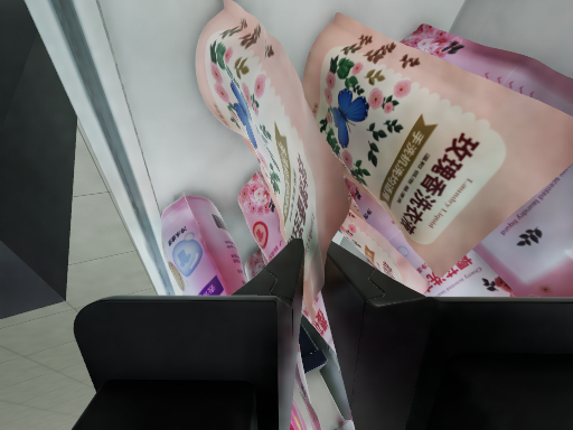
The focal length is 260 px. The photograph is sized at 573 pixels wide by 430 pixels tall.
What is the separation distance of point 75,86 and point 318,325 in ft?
0.712

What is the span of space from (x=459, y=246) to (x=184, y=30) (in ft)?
0.653

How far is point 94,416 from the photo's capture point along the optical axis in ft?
0.116

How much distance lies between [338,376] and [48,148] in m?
0.660

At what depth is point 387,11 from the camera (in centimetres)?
19.7

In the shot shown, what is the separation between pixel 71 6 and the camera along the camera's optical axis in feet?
0.427

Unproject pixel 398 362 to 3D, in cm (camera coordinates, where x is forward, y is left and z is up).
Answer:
(4.5, -1.9, -2.5)

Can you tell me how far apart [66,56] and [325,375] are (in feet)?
2.424

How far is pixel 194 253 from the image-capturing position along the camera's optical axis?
0.202m

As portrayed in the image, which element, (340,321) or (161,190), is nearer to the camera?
(340,321)

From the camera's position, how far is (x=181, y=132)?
0.647ft

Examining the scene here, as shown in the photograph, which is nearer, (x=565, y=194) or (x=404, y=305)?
(x=404, y=305)

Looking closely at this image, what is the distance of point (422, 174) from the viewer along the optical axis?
142mm

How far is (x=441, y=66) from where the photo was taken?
123 millimetres

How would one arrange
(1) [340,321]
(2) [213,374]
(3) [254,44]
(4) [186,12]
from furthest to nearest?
(4) [186,12], (3) [254,44], (1) [340,321], (2) [213,374]

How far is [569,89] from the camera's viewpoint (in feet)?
0.442

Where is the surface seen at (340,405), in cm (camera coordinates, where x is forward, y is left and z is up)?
(60.3, -12.5, -44.0)
